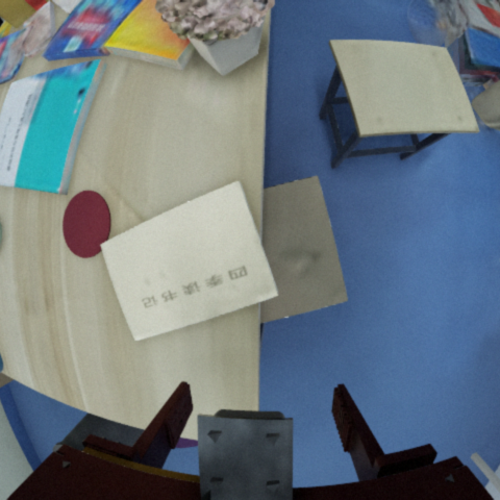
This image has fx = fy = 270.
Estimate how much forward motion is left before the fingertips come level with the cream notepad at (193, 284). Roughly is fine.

0.13 m ahead.

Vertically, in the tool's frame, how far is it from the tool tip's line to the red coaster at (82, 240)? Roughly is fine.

Shift 0.10 m up to line up.

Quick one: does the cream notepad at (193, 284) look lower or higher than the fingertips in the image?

In the image, the cream notepad at (193, 284) appears higher than the fingertips.

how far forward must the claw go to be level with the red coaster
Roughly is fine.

Around 0.14 m to go.

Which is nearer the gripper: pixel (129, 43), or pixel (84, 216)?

Pixel (84, 216).

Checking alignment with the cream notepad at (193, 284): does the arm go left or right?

That's left.

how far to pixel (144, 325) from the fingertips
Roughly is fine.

0.19 m.

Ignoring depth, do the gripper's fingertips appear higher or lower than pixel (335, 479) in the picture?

In the picture, the gripper's fingertips appear higher than pixel (335, 479).

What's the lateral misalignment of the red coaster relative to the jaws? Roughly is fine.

About 0.24 m to the left, I think.

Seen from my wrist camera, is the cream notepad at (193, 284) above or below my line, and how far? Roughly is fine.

I'd say 0.05 m up.

